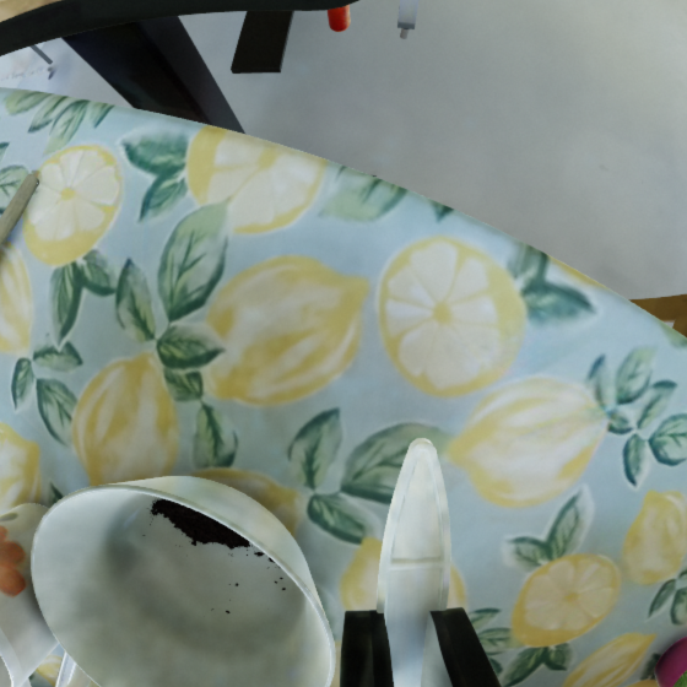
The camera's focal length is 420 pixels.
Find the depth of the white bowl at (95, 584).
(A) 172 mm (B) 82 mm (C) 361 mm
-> A
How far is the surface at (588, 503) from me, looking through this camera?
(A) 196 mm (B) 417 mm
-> A
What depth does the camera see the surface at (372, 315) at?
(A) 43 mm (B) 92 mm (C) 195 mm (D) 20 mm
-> C
